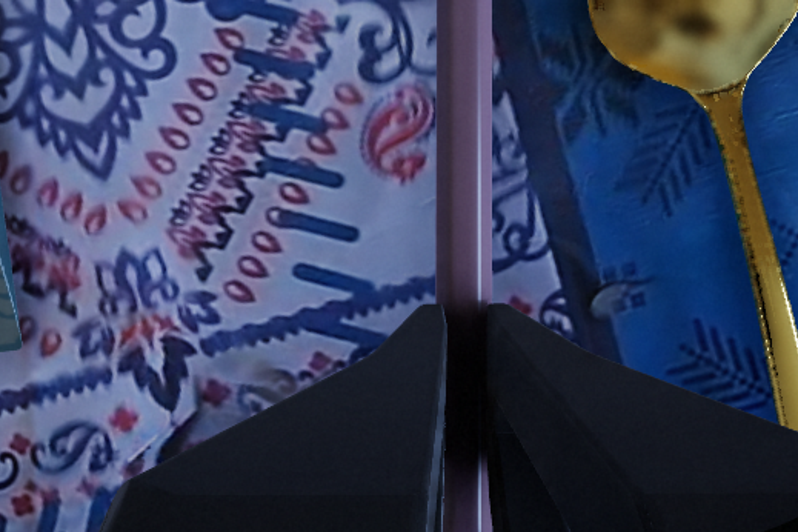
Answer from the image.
Compute the distance between the fingertips and the gold spoon.
A) 1.4 in
B) 5.0 in
C) 2.2 in
D) 3.3 in
D
